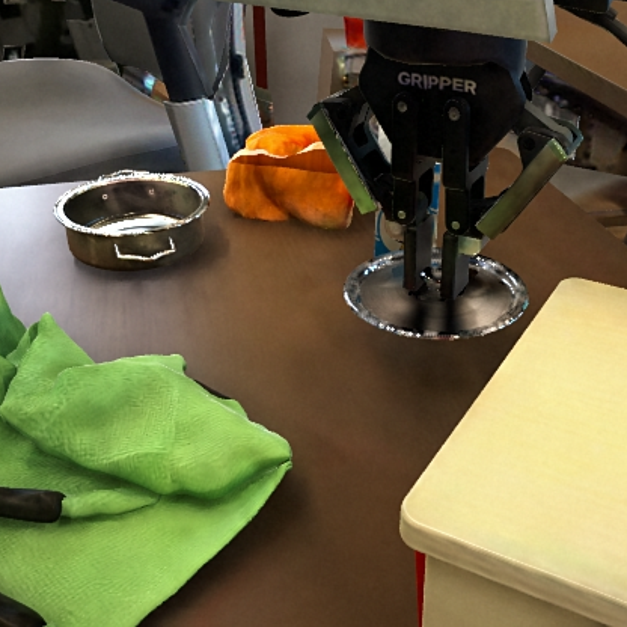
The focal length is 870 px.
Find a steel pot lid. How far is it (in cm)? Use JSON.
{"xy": [382, 290], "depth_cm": 46.0}
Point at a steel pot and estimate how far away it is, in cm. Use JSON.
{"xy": [157, 204], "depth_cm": 62.3}
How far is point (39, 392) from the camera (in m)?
0.38
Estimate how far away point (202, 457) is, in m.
0.37
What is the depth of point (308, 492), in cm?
38.1
